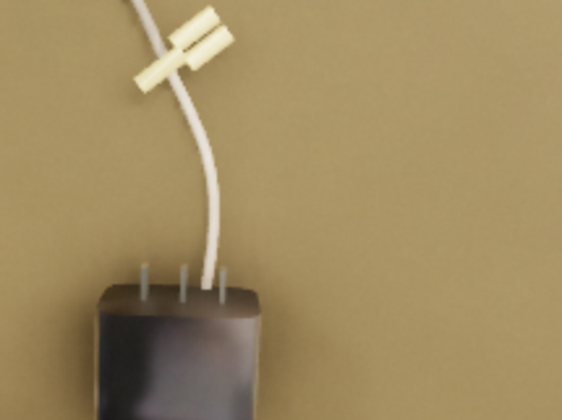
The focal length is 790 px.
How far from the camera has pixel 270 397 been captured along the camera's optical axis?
0.156m

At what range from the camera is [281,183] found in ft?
0.491

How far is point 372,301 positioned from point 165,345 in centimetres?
4.4

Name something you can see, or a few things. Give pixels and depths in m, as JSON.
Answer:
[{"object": "black switch", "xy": [184, 374], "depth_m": 0.132}]

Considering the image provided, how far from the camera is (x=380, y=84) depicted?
148mm

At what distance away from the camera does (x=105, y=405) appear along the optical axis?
132mm

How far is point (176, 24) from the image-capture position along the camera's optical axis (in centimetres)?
14.4

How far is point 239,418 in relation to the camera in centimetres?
13.4

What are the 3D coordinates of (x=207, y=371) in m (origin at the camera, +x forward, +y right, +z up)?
(0.132, -0.013, -0.027)

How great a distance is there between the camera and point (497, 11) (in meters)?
0.148

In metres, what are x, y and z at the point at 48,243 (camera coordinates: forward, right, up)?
(0.148, -0.045, -0.007)

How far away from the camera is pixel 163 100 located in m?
0.146

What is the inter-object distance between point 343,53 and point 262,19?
1.6 centimetres

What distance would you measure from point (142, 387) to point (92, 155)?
0.146 ft
